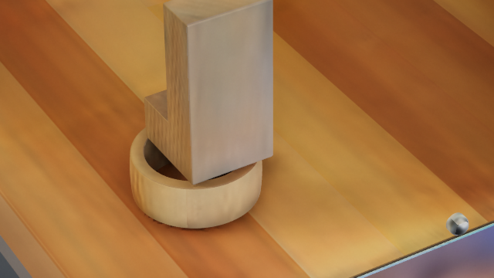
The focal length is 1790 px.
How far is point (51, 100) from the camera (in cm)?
59.3
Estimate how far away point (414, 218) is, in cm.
54.1
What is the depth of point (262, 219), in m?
0.541
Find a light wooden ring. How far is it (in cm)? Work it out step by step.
Position in the image: (214, 205)
Edges: (129, 168), (254, 204)
Size in pixels = sqrt((254 - 129)^2 + (204 - 168)^2) = 130 px
Real size: about 3.9 cm
Depth = focal length * real size / size in pixels = 1790 * 3.9 / 130 = 53.7 cm
